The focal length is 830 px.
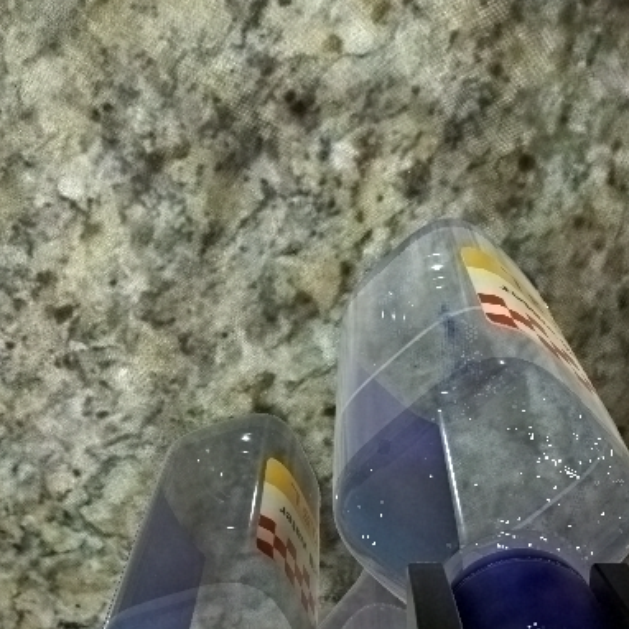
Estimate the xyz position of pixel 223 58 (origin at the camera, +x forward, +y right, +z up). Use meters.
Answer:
(0.321, -0.033, 0.093)

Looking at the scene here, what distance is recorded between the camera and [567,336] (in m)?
0.355

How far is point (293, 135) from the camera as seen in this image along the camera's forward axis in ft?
1.082

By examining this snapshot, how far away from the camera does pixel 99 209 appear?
1.127ft

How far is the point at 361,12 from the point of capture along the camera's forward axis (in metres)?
0.313

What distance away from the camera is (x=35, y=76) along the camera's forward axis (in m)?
0.326

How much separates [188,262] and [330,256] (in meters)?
0.058

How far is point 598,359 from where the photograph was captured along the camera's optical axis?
35.9 centimetres

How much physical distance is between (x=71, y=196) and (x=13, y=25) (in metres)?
0.062

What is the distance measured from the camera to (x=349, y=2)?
31.2 cm

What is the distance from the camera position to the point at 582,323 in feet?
1.157

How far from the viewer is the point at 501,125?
325mm

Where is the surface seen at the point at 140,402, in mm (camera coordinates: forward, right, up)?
(374, -76, -40)

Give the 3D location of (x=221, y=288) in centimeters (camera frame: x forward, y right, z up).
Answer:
(35.3, -3.8, 1.0)
